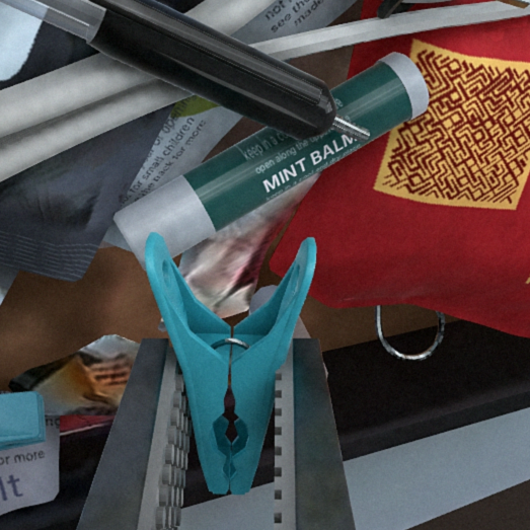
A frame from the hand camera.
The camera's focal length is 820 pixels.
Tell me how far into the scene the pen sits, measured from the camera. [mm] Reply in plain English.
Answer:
The estimated depth of the pen from the camera is 136 millimeters.
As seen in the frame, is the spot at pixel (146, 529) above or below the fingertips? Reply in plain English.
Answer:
The spot at pixel (146, 529) appears below the fingertips in the frame.
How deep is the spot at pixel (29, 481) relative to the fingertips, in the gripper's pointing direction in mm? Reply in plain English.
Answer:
The fingertips would draw level with the spot at pixel (29, 481) after a forward move of 31 millimeters.
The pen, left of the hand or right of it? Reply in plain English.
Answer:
For alignment with the pen, the direction of travel is left.
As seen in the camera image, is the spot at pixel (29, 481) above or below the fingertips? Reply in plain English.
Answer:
The spot at pixel (29, 481) appears below the fingertips in the camera image.
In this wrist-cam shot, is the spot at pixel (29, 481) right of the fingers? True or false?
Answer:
false
